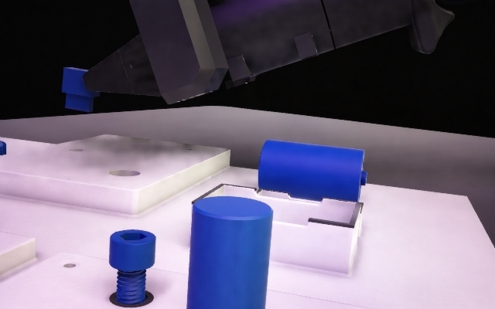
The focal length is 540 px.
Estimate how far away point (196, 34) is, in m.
0.243
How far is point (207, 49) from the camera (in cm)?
24.6
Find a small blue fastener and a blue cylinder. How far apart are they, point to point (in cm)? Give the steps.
Small blue fastener: at (125, 259), depth ≈ 14.5 cm
Blue cylinder: at (216, 232), depth ≈ 9.9 cm
Offset in the image plane ≈ 3.0 cm
Depth offset = 14.5 - 9.9 = 4.6 cm
Total distance = √(offset in the image plane² + depth offset²) = √(3.0² + 4.6²) = 5.5 cm
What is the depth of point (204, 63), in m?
0.244
